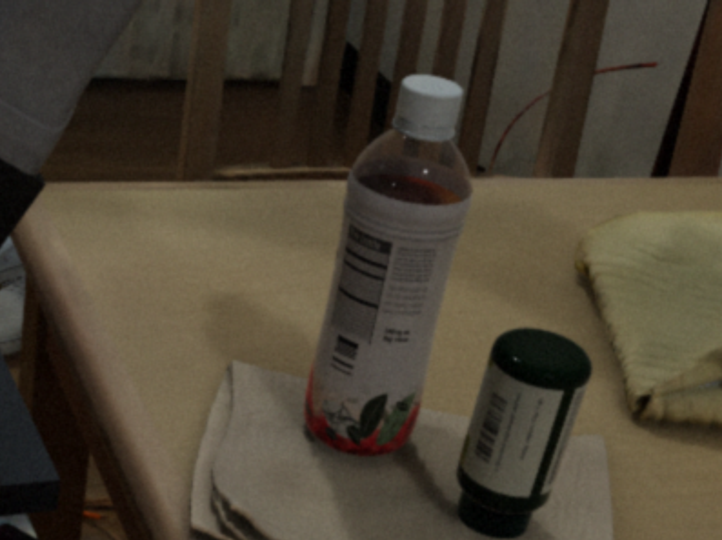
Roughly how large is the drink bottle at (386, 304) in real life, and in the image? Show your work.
Physical span ≈ 17.7 cm
Edge pixels: (356, 456), (419, 140)
Span in the image = √((419 − 356)² + (456 − 140)²) = 322 px
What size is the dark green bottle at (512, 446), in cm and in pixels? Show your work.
Physical span ≈ 9.5 cm
Edge pixels: (491, 510), (550, 332)
Span in the image = √((550 − 491)² + (510 − 332)²) = 188 px
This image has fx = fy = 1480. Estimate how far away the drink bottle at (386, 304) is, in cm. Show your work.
Distance = focal length × physical span ÷ span in the image = 1480 × 17.7 ÷ 322 = 81.4 cm
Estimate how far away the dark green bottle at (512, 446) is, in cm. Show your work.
Distance = focal length × physical span ÷ span in the image = 1480 × 9.5 ÷ 188 = 74.8 cm
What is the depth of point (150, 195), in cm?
109.4
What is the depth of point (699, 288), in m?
0.991
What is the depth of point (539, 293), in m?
1.050
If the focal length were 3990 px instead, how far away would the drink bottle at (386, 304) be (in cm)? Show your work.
Distance = focal length × physical span ÷ span in the image = 3990 × 17.7 ÷ 322 = 219.3 cm
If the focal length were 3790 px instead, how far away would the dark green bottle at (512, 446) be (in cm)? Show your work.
Distance = focal length × physical span ÷ span in the image = 3790 × 9.5 ÷ 188 = 191.5 cm
